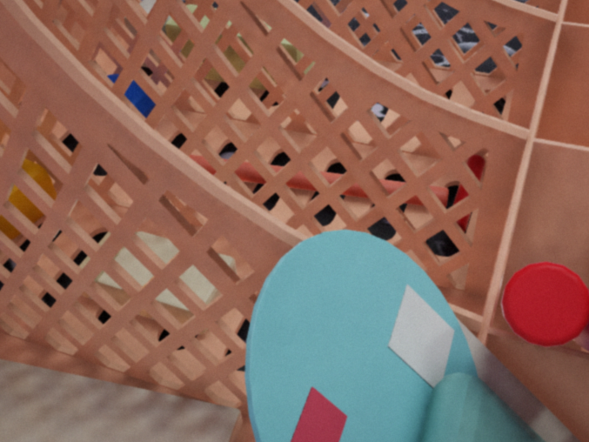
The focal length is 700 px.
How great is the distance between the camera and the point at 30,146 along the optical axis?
177 millimetres

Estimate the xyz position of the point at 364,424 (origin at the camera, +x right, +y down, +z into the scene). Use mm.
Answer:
(12, 36, 123)

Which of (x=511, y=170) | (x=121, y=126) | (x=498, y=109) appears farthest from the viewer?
(x=498, y=109)

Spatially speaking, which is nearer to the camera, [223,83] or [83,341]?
[83,341]

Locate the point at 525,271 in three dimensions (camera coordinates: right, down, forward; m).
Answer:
(0.041, 0.009, 0.123)

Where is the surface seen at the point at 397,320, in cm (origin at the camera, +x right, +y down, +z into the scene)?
(2.0, 2.0, 13.8)

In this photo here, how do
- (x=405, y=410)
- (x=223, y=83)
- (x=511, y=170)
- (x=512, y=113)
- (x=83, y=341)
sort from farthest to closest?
1. (x=223, y=83)
2. (x=512, y=113)
3. (x=83, y=341)
4. (x=511, y=170)
5. (x=405, y=410)

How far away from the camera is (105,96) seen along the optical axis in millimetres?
155

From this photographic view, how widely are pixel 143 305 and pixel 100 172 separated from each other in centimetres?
14.9

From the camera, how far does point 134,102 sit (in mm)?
336

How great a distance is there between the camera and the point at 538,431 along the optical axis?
158mm

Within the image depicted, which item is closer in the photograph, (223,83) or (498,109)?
(498,109)

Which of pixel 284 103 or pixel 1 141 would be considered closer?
pixel 284 103

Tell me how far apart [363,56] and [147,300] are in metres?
0.098

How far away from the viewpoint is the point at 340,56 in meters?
0.214

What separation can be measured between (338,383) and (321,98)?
0.219 meters

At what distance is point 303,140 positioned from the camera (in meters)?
0.338

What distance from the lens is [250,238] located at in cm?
16.8

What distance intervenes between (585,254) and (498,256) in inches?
2.75

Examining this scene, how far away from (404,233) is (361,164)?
0.109 ft

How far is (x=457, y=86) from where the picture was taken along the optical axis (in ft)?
1.195

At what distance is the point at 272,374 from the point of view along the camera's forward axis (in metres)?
0.113
